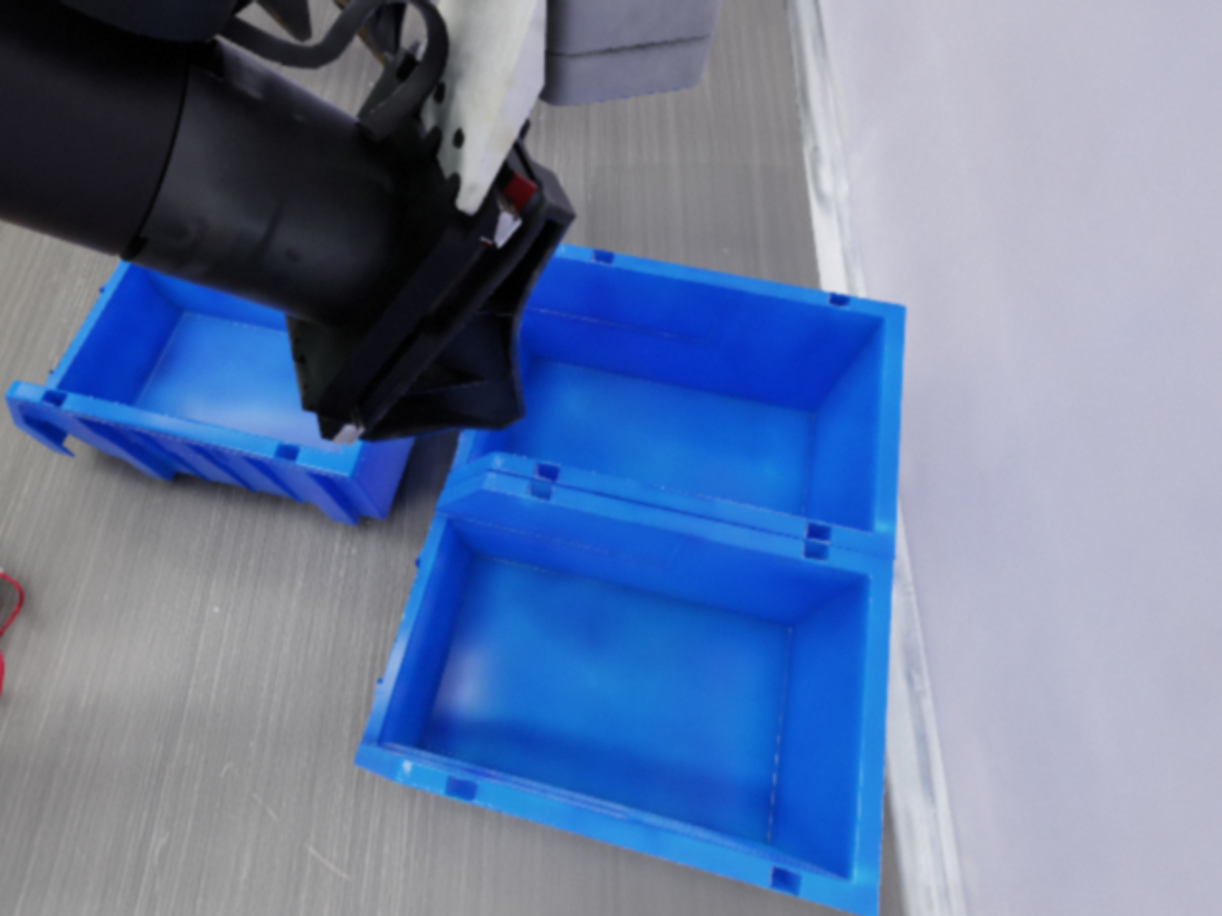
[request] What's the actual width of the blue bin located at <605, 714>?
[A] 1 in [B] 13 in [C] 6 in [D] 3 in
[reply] C
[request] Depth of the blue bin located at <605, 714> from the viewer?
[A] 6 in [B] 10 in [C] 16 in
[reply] C
